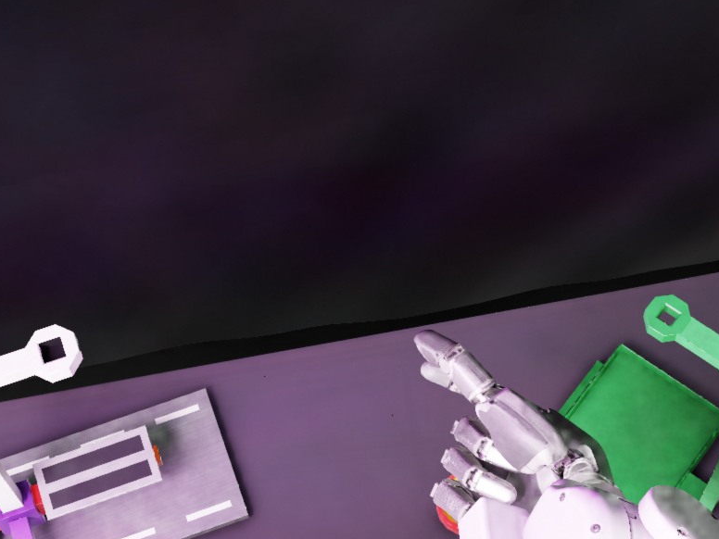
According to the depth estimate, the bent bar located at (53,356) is 1.0 meters from the camera.
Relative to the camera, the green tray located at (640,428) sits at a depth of 1.3 meters.
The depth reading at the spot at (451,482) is 1.1 meters.
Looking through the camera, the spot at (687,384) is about 1.3 meters away.
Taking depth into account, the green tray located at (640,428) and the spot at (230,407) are 0.3 meters apart.
